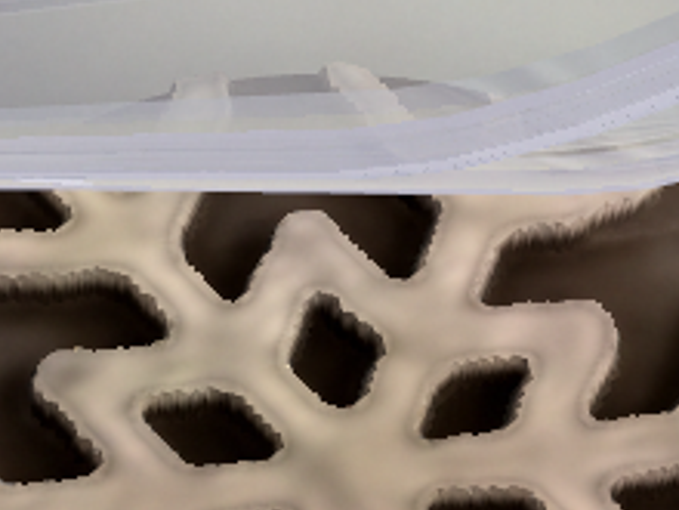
| the spot at pixel (x=652, y=338) depth estimate | 14cm |
| the spot at pixel (x=652, y=338) ↔ the spot at pixel (x=288, y=357) distance | 2cm |
| depth at the spot at pixel (x=628, y=273) | 14cm |
| the spot at pixel (x=449, y=508) z distance from camera | 13cm |
| the spot at pixel (x=436, y=505) distance from viewpoint | 13cm |
| camera-to-spot at pixel (x=600, y=434) distance | 13cm |
| estimated 3D distance, the spot at pixel (x=628, y=273) to the spot at pixel (x=637, y=409) | 1cm |
| depth to the spot at pixel (x=288, y=357) | 13cm |
